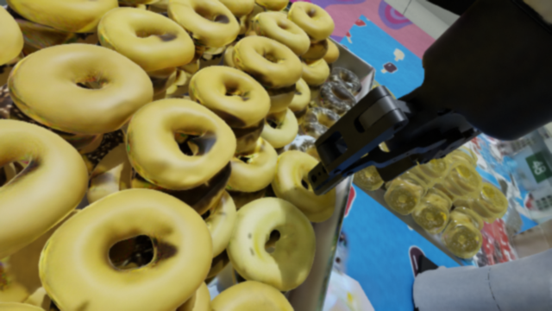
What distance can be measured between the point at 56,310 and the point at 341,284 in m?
0.440

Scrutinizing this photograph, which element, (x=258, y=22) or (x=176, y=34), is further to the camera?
(x=258, y=22)

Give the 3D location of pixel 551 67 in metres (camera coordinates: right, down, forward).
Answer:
(0.117, -0.037, 0.110)

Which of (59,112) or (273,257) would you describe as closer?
(59,112)

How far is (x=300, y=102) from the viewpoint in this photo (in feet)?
1.169

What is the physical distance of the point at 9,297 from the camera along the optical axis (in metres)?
0.145

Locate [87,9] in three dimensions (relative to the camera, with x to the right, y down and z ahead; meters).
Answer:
(-0.160, -0.124, 0.220)

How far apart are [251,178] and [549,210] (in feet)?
3.675

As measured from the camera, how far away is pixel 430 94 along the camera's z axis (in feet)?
0.478

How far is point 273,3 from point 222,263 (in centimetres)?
36.0

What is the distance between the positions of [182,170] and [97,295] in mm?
76

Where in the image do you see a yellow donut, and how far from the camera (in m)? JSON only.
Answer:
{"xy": [248, 228], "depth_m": 0.221}

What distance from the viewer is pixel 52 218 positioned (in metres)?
0.131

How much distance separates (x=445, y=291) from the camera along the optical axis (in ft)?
1.563

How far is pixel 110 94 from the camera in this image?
173 mm

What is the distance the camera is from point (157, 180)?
0.542 ft

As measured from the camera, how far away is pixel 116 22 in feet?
0.723

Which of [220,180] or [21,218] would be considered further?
[220,180]
